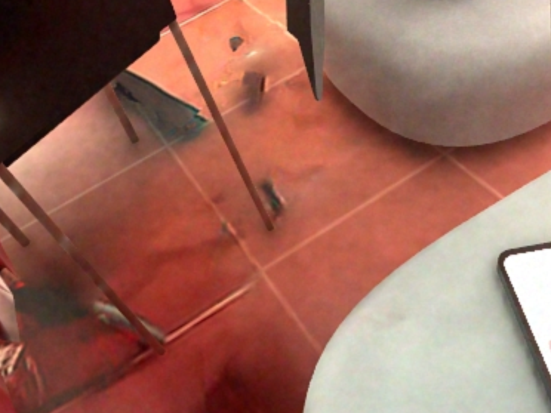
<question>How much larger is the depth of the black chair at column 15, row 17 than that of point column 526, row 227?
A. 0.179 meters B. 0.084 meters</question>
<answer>A</answer>
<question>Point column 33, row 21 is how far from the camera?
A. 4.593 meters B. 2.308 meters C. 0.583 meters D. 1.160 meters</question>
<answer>C</answer>
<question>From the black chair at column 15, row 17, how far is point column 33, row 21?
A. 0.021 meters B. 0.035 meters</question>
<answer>A</answer>
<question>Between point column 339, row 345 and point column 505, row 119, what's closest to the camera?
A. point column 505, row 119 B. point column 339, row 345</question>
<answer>B</answer>
